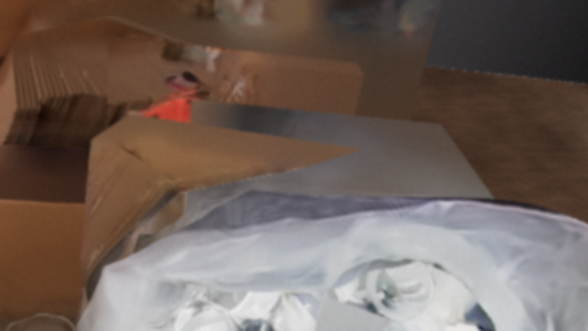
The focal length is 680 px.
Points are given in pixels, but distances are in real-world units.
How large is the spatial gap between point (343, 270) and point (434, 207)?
0.157 meters

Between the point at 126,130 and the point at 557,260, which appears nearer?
the point at 126,130

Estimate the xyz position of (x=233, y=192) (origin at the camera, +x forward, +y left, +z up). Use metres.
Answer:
(0.993, 0.088, -0.039)

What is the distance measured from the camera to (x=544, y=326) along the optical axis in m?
0.763

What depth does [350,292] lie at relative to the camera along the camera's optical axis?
95.0 cm

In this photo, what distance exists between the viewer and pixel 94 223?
801 millimetres

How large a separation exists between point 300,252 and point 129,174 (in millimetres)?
219

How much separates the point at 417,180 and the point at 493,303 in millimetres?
287

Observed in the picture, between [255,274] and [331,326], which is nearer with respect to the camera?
[255,274]

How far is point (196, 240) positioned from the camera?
0.735m

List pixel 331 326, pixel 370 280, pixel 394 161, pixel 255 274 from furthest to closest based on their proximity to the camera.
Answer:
pixel 394 161 → pixel 370 280 → pixel 331 326 → pixel 255 274

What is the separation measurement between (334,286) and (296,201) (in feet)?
0.333

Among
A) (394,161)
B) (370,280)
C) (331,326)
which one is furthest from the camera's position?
(394,161)

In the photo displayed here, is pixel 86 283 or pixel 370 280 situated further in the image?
pixel 370 280

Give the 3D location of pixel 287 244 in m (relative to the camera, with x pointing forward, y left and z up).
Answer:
(0.733, 0.007, -0.085)

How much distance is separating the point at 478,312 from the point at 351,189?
253 millimetres

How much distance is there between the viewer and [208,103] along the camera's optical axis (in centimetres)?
120.9

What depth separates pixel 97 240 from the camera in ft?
2.668

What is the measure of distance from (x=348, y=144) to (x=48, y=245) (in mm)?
518

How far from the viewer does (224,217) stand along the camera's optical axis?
2.481ft

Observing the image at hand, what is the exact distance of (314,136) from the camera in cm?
116.1

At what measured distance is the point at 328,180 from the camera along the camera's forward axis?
102.9 cm

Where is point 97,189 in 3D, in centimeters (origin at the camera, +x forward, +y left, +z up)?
(78.0, 22.8, -2.8)
